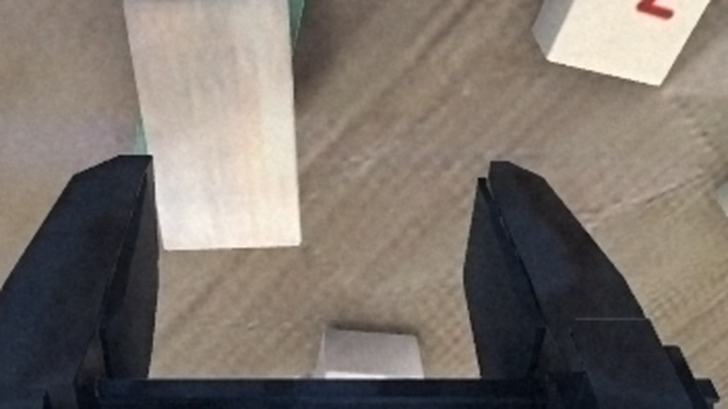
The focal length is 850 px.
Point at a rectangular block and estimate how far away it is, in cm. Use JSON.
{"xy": [174, 17], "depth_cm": 15.5}
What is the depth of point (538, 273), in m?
0.113
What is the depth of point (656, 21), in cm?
18.9
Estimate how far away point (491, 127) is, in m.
0.223
